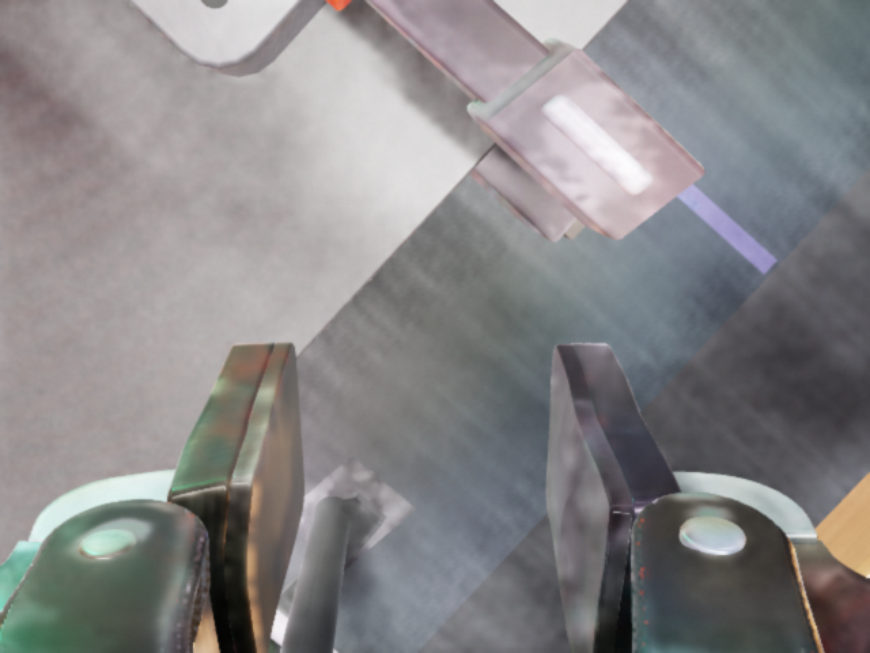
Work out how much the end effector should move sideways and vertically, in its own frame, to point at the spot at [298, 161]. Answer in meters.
Left by 0.026m and up by 0.011m
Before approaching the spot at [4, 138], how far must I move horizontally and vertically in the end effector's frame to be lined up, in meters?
Left by 0.085m and up by 0.016m
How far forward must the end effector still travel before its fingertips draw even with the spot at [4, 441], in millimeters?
81mm
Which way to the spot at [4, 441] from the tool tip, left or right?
Left
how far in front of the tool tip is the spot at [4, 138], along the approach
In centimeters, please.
9.5cm
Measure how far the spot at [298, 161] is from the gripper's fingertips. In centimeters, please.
10.0cm
